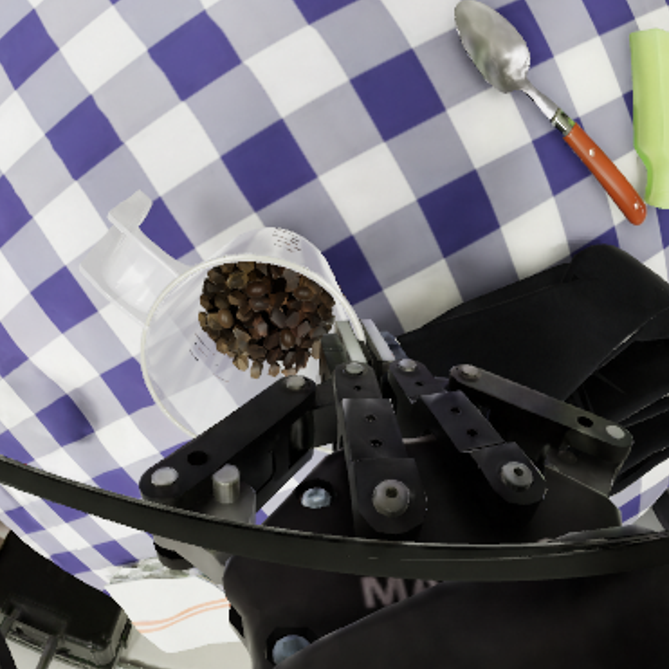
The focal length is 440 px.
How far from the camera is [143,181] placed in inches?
9.20

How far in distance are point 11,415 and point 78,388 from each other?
0.09m

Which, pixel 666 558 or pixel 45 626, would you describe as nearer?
pixel 666 558

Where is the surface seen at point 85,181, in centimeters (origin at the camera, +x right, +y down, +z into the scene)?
(-15.4, -9.7, 22.9)

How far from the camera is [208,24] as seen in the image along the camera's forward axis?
0.20 m

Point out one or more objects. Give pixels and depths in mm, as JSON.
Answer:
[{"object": "red-handled spoon", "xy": [493, 29], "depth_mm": 197}, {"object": "clear plastic measuring cup", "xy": [175, 334], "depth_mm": 177}, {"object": "green bottle", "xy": [664, 141], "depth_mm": 208}]

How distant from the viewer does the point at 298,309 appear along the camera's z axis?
0.20m

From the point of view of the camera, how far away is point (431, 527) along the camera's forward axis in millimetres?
77

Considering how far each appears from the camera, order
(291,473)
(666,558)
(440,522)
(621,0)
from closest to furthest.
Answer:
(666,558), (440,522), (291,473), (621,0)

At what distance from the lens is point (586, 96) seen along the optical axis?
0.735ft

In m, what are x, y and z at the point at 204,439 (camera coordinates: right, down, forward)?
(-0.029, 0.024, 0.095)

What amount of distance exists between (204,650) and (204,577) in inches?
43.52

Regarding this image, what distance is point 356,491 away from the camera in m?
0.08

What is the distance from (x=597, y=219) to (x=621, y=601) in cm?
29.4

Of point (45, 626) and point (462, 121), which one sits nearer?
point (462, 121)

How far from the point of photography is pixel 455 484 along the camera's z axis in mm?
88

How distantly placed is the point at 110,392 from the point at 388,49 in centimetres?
30.4

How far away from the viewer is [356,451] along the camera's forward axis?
0.09 metres
